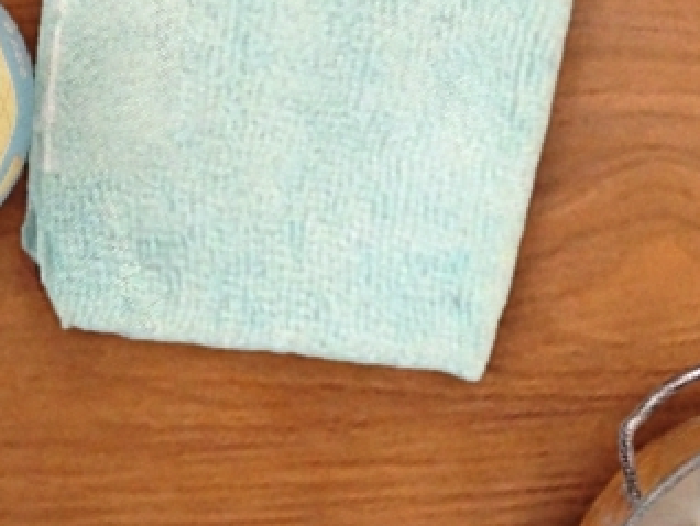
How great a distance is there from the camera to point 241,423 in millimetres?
179

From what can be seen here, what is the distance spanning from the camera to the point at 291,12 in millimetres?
153

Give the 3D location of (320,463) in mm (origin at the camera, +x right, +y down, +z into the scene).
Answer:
(-7, 48, 183)

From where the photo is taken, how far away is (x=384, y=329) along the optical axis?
6.67 inches

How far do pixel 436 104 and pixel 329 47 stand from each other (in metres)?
0.025

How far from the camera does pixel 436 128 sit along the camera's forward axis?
16.0 cm

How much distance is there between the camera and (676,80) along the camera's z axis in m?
0.171

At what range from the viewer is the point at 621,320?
183 millimetres

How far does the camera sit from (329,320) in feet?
0.550

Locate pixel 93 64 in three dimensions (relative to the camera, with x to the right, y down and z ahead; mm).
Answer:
(-51, -41, 150)

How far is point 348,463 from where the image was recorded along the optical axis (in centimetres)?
18.4

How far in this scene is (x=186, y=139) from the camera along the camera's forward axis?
0.156m

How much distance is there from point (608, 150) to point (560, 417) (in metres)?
0.065

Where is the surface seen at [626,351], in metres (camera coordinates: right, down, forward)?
(0.068, 0.020, 0.184)
